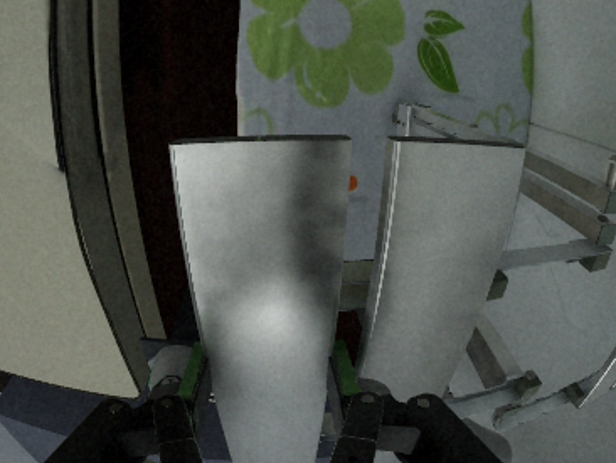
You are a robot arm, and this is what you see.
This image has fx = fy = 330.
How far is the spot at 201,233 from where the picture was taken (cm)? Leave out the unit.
10.3

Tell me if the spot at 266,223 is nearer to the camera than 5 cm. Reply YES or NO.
NO

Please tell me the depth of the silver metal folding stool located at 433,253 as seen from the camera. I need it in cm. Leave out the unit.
11.6

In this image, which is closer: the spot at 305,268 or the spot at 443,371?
spot at 305,268

